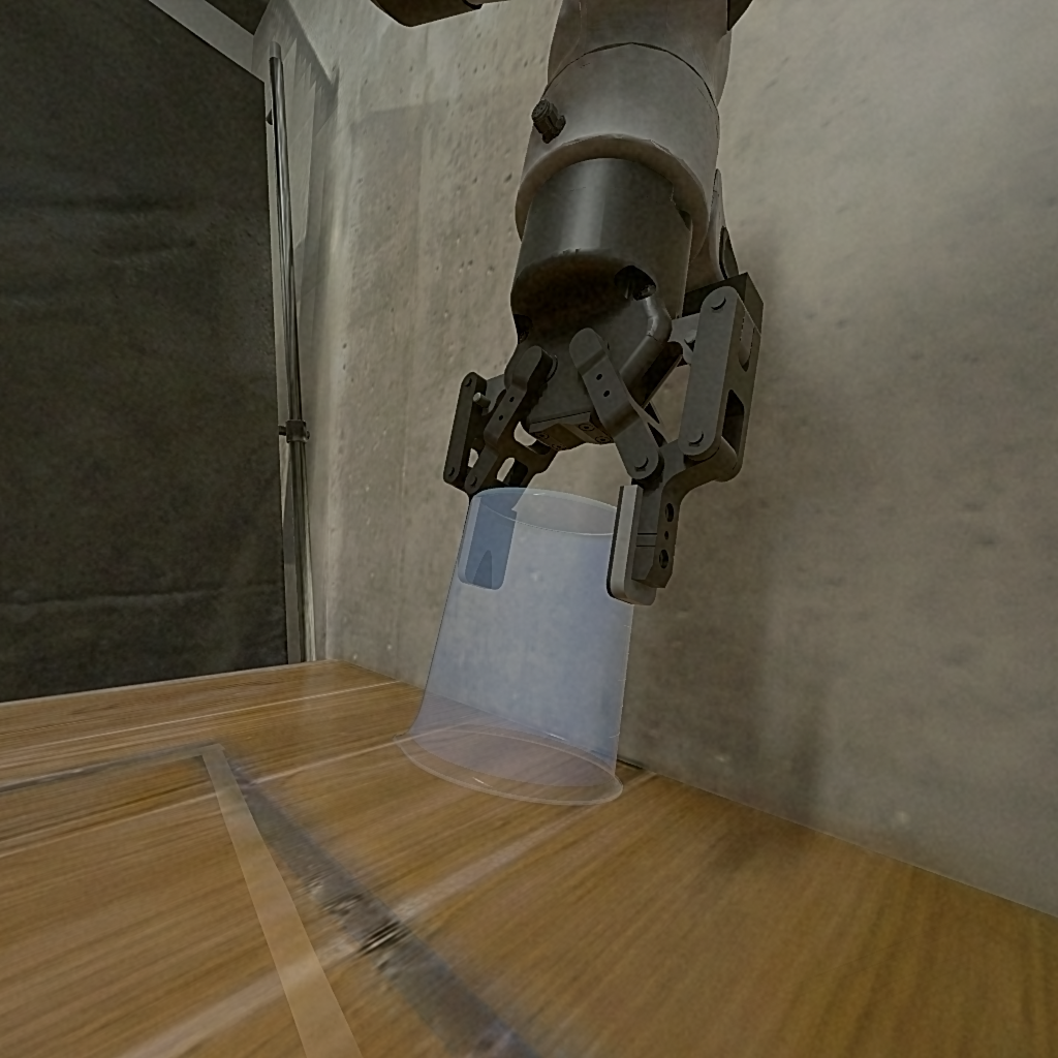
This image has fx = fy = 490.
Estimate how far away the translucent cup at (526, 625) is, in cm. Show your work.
Real size ≈ 9.3 cm
Endpoints: (503, 796), (546, 489)
Apparent size = √((546 - 503)² + (796 - 489)²) = 310 px
Depth = focal length × real size / apparent size = 490 × 9.3 / 310 = 14.7 cm
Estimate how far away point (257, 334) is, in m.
0.699
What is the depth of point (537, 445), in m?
0.235
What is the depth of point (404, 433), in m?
0.641
